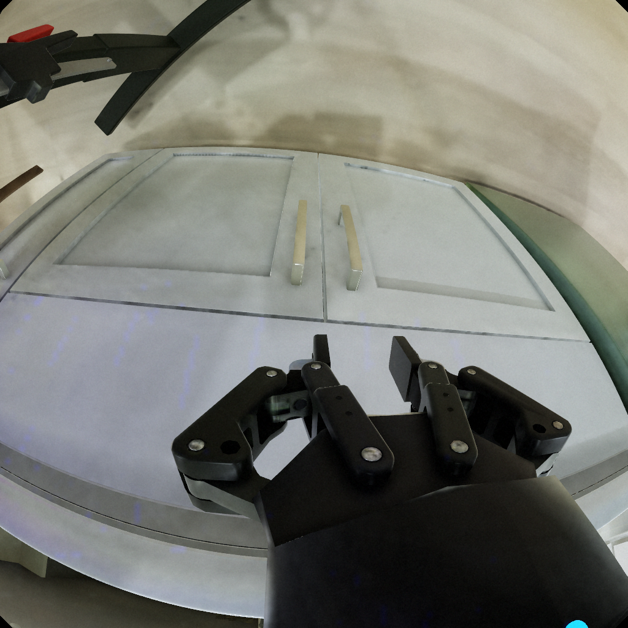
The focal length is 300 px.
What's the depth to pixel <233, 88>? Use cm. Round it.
64 centimeters

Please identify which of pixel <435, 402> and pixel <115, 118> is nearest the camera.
Pixel <435, 402>

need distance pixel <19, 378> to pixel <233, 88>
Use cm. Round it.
81 centimeters

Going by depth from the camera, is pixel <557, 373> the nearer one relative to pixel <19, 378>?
No

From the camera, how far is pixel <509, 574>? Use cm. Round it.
2 centimeters

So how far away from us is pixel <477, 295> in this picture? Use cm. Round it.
37 centimeters

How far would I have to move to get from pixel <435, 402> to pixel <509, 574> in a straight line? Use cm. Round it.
7 centimeters

